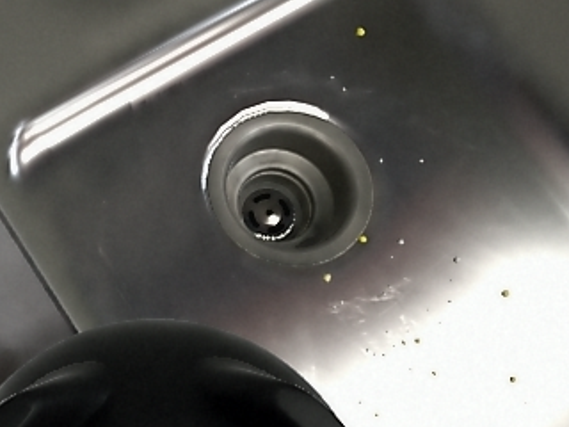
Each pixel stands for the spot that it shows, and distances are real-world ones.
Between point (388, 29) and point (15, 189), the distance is 29 cm.
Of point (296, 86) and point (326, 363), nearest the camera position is point (326, 363).
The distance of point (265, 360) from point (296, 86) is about 29 cm.
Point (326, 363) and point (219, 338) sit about 22 cm from each other.
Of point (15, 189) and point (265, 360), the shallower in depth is point (265, 360).
